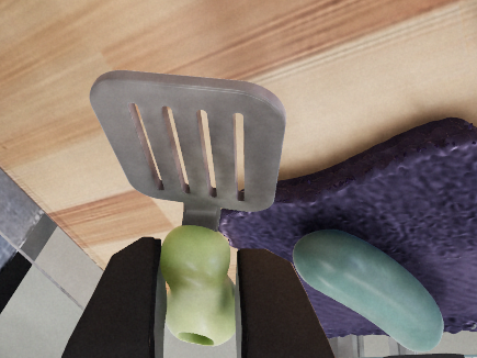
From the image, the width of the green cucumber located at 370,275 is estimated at 0.9 inches.
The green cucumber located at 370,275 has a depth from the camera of 5.4 inches.
